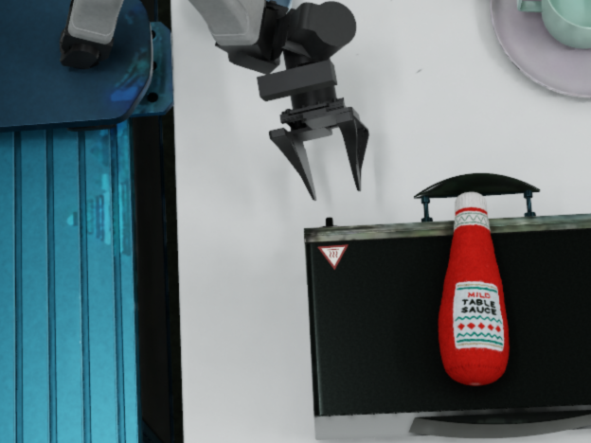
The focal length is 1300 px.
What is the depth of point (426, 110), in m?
1.783
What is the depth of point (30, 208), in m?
1.787
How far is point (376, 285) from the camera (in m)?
1.509
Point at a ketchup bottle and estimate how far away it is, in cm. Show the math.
Position in the image: (464, 330)
Endpoints: (466, 192), (476, 386)
Span in pixels = sqrt((476 - 466)**2 + (386 - 192)**2) = 194 px
Physical span ~ 22.8 cm
Distance = focal length * physical span / span in pixels = 1300 * 22.8 / 194 = 152.8 cm
